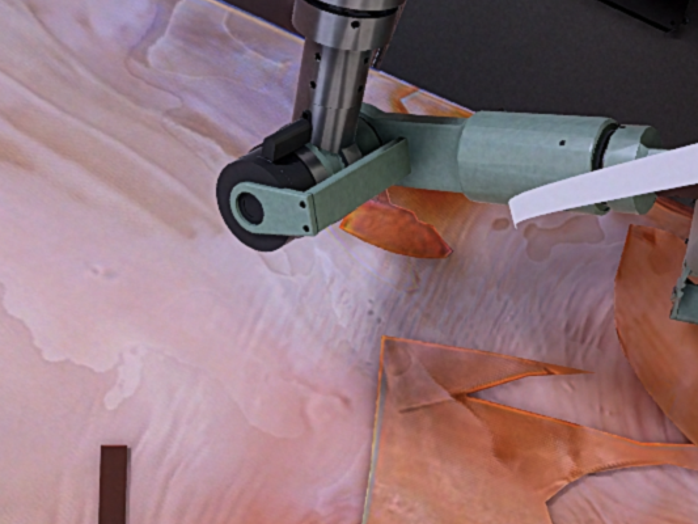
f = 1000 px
Q: Find the depth of the orange sheet seen at column 491, row 493.
A: about 86.8 cm
Q: Of the spot at pixel column 470, row 464 and the spot at pixel column 605, row 8, which lies nearer to the camera?
A: the spot at pixel column 470, row 464
Q: Please tell me the depth of the reddish brown scrap seen at column 389, row 235 as seen from the camera.
A: about 87.8 cm
Q: Looking at this photo, is the spot at pixel column 667, row 290 or the spot at pixel column 364, row 132 farther from where the picture was taken?
A: the spot at pixel column 667, row 290
Q: Compare the depth of the spot at pixel column 351, row 8 and the spot at pixel column 589, row 472; which is closer to the camera?
A: the spot at pixel column 351, row 8
Q: From this vantage point, how far off is the spot at pixel column 445, row 440?
A: about 86.4 cm
